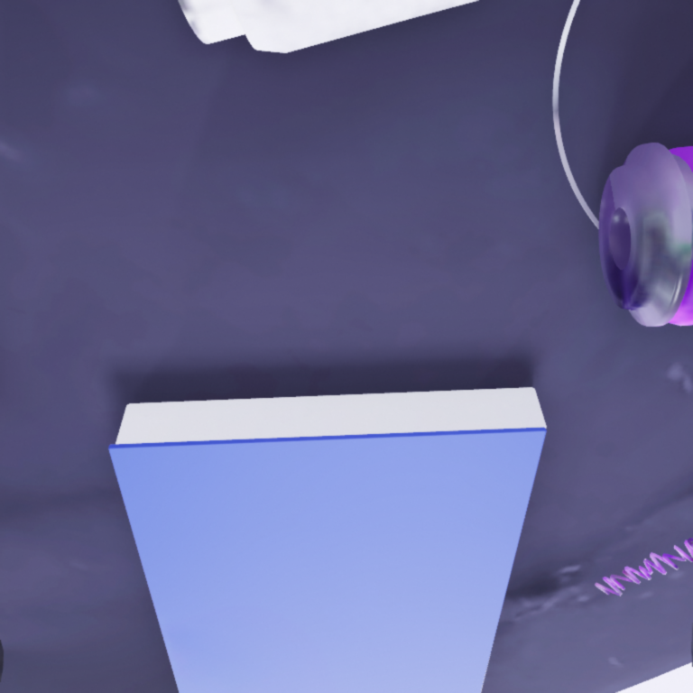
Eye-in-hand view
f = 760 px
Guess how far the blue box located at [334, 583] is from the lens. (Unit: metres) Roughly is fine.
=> The camera is 0.13 metres from the blue box located at [334, 583].
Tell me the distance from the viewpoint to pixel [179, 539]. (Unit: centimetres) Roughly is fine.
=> The depth is 12 centimetres.
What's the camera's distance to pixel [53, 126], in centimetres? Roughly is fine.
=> It's roughly 9 centimetres from the lens.
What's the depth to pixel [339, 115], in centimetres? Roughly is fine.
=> 9 centimetres from the camera.
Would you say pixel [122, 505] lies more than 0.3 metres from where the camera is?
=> No
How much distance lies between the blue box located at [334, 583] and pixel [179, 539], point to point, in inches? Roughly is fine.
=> Just about 1 inch.
